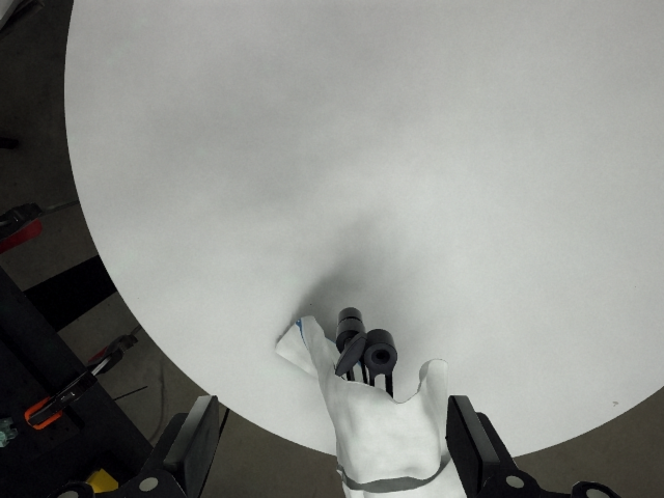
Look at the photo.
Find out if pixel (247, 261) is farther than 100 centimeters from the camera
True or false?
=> False
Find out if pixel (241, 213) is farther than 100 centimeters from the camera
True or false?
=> False
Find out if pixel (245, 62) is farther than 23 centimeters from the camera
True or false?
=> True
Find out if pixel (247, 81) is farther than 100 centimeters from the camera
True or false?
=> False
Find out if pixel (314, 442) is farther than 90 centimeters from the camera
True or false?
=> False
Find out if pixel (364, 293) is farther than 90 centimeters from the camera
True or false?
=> False
